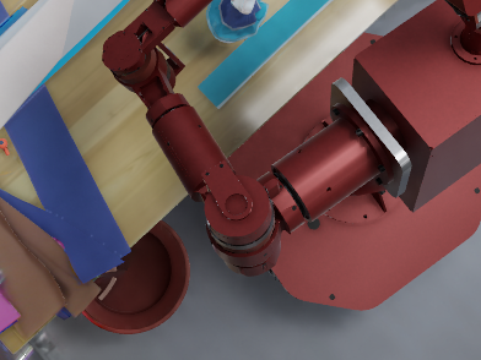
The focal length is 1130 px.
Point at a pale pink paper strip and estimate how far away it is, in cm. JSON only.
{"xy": [33, 58], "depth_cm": 196.1}
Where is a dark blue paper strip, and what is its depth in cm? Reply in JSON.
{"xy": [86, 250], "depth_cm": 192.5}
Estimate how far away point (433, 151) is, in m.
1.45
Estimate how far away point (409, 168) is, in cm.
146.8
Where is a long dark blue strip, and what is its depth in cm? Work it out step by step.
Location: (74, 179)
Endpoints: (36, 194), (88, 167)
Size in the image = sqrt((88 - 36)**2 + (194 - 167)**2) = 59 px
Real size ~ 9.7 cm
Distance = focal length * real size / size in the image = 1130 * 9.7 / 59 = 185.8 cm
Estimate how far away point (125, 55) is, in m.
1.65
